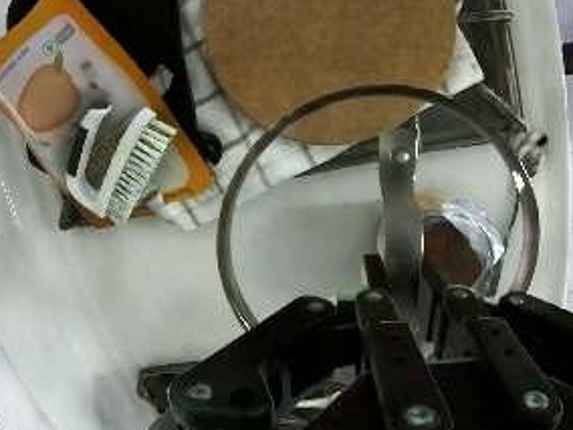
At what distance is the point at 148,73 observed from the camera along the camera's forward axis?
278 millimetres

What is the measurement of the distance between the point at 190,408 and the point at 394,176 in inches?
4.91

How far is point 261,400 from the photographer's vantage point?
0.251 ft

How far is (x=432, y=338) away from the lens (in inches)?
5.02

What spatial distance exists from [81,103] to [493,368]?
11.44 inches

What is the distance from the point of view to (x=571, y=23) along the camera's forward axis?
1.023m

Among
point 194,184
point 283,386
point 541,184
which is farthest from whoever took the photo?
point 541,184

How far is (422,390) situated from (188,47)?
271 millimetres

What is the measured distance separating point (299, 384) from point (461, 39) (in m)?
0.265

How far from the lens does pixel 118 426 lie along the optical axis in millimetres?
421

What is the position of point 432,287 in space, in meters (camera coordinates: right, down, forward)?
(0.050, 0.025, 0.128)

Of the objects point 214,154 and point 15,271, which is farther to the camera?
point 15,271

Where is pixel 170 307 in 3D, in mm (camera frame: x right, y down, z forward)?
(-118, 92, 383)

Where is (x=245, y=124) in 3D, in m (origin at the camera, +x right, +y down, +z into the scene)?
(-0.031, -0.066, 0.285)

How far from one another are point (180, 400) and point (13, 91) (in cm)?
25.6

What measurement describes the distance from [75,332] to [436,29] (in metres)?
0.454

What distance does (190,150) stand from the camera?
280mm

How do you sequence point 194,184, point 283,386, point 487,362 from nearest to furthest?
point 487,362 → point 283,386 → point 194,184

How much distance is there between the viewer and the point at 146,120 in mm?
247

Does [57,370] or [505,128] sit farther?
[57,370]

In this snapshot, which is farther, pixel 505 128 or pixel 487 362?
pixel 505 128

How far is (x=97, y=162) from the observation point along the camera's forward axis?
11.59 inches

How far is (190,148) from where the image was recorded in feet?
0.915
